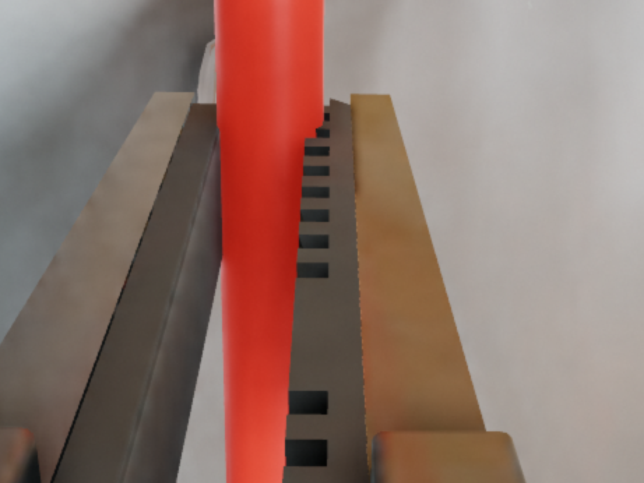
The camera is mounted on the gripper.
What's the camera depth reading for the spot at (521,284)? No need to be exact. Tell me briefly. It's about 0.17 m away.
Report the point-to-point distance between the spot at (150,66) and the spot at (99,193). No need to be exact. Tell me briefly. Roughly 0.32 m in a straight line.
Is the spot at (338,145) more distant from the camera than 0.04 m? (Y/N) Y
